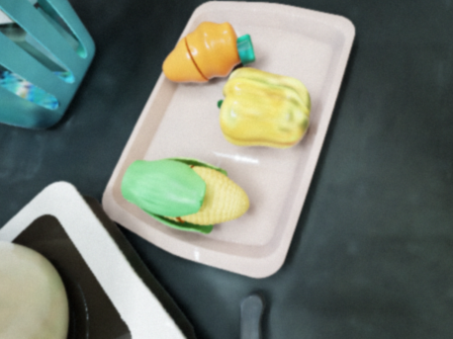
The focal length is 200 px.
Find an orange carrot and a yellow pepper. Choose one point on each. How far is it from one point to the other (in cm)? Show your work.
Orange carrot: at (207, 44), depth ≈ 14.9 cm
Yellow pepper: at (278, 110), depth ≈ 12.1 cm
Gap across the image ≈ 7.7 cm
Depth gap = 14.9 − 12.1 = 2.8 cm
Distance = √(gap across the image² + depth gap²) = √(7.7² + 2.8²) = 8.2 cm
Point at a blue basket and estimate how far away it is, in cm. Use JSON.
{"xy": [24, 86], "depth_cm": 21.6}
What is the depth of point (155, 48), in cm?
20.7
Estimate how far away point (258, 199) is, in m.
0.154
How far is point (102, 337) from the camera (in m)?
0.116
